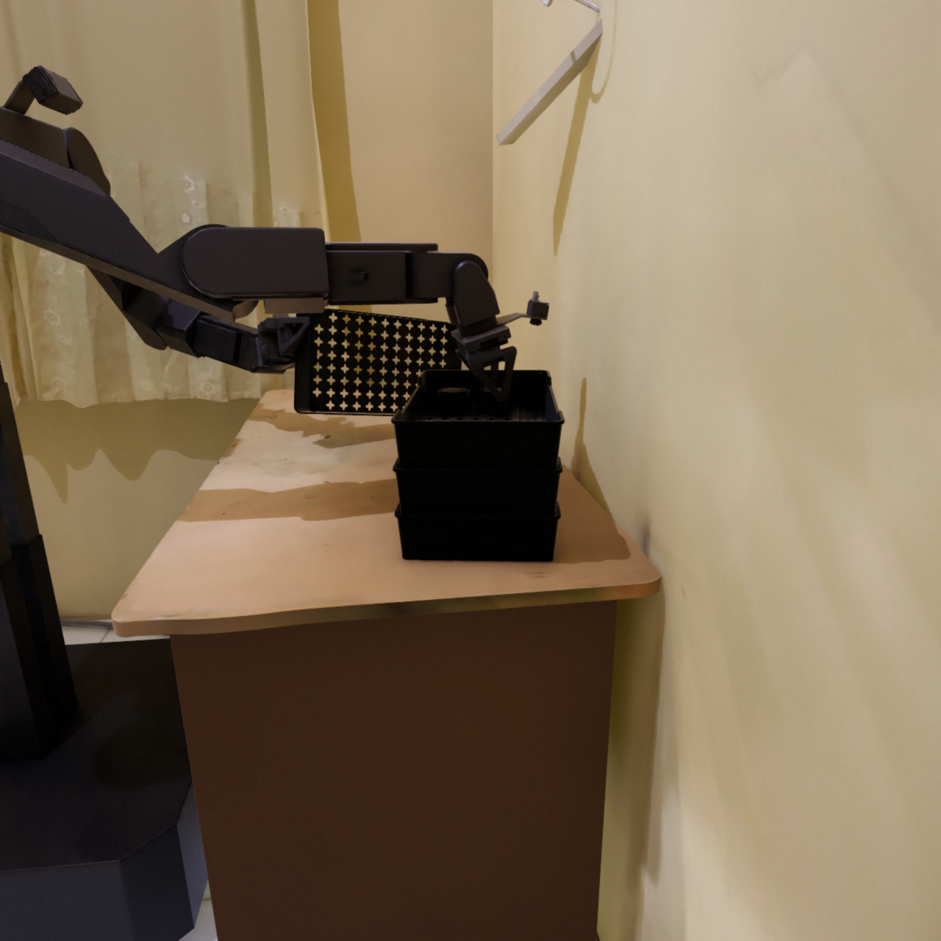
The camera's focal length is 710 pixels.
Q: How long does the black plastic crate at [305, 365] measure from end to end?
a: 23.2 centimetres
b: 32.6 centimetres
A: b: 32.6 centimetres
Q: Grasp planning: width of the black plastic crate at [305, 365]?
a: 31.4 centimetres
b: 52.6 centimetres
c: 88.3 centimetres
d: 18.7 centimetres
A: d: 18.7 centimetres
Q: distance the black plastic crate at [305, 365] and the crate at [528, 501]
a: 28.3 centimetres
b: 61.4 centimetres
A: b: 61.4 centimetres
